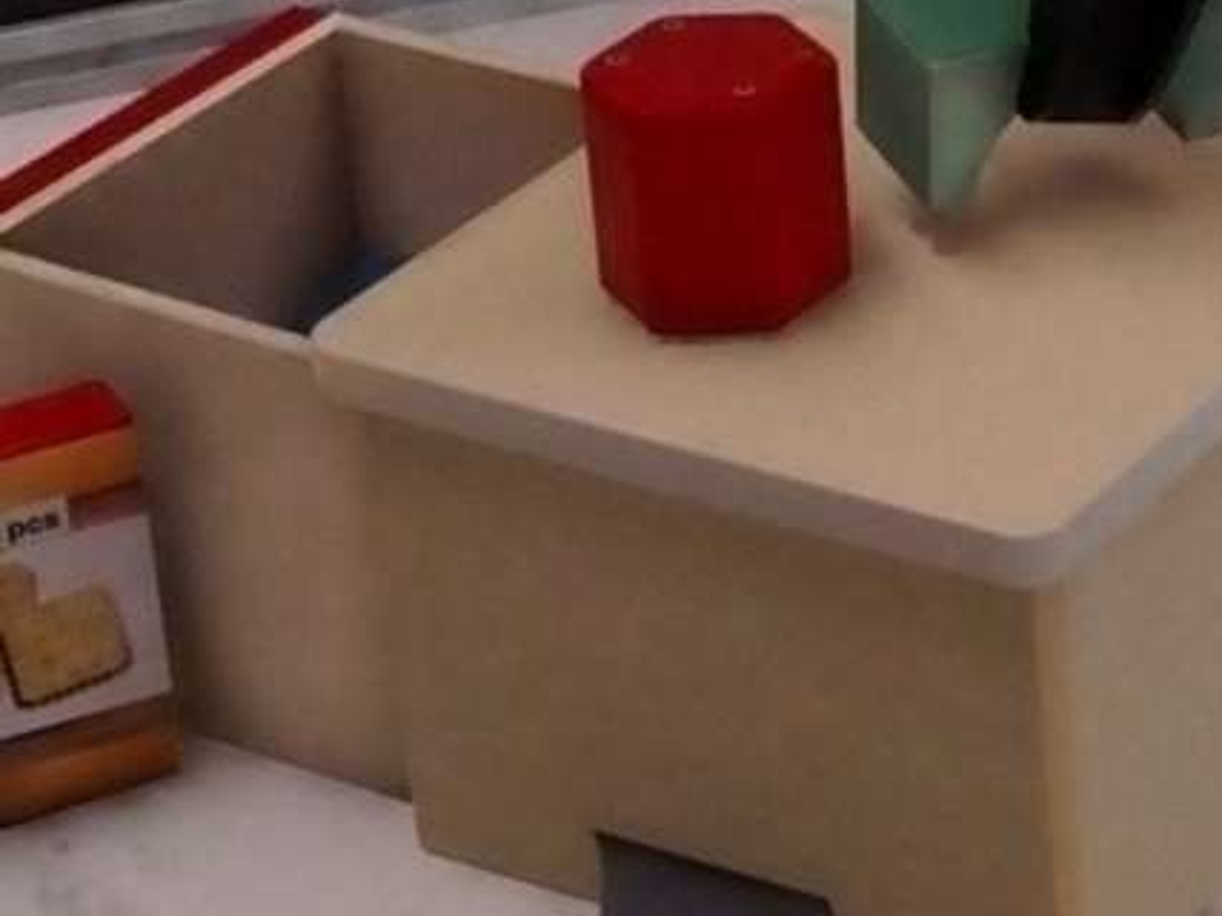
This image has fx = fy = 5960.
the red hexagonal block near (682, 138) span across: 4.3 centimetres
